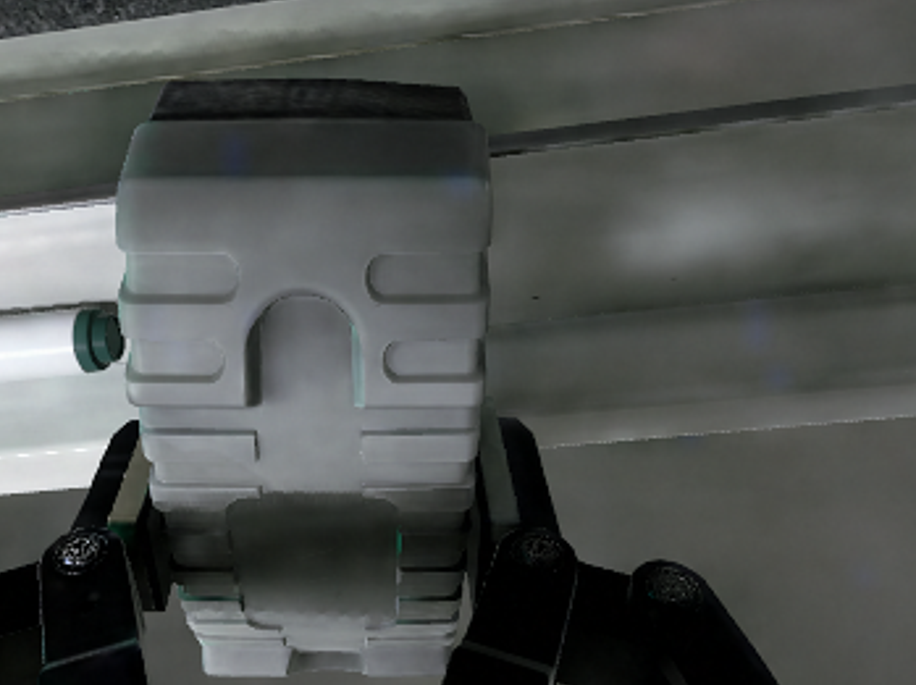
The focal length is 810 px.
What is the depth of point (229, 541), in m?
0.136
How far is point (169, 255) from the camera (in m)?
0.116
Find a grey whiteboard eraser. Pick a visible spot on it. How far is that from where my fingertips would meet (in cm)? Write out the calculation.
Where the fingertips would meet: pixel (325, 418), depth ~ 16.9 cm
Grey whiteboard eraser: pixel (342, 211), depth ~ 11.5 cm
Ahead = object depth - fingertip depth = 11.5 - 16.9 = -5.4 cm
Right of the fingertips ~ 0.5 cm
Down from the fingertips ~ -3.8 cm
Distance = sqrt(ahead**2 + right**2 + down**2) = sqrt((-5.4)**2 + 0.5**2 + (-3.8)**2) = 6.6 cm
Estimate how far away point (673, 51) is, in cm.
74.4
